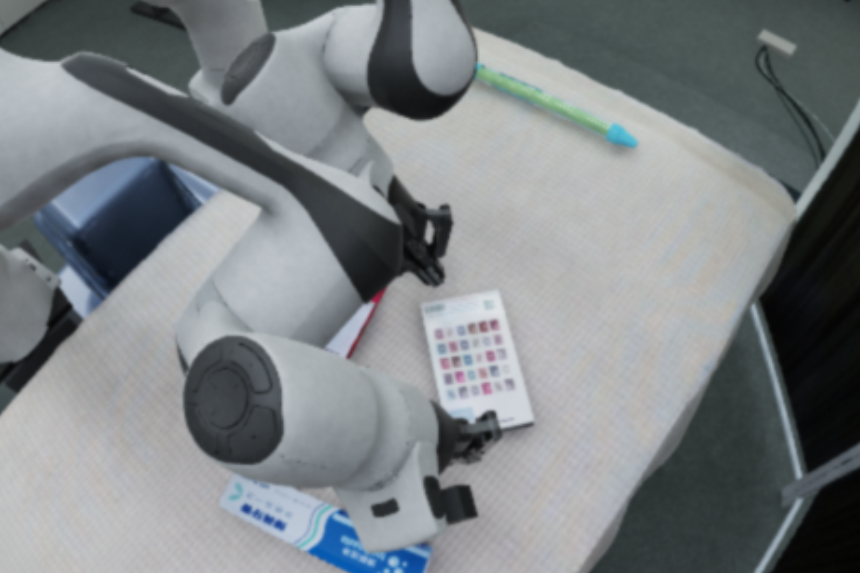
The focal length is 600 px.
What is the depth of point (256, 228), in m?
0.360
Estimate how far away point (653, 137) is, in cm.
85.8
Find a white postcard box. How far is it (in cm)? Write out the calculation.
Location: (461, 336)
Endpoints: (435, 373), (516, 356)
Size in pixels = √((516 - 435)² + (373 - 356)²) = 83 px
Physical size ≈ 9.3 cm
Depth = focal length × physical size / size in pixels = 600 × 9.3 / 83 = 67.2 cm
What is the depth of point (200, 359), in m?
0.307
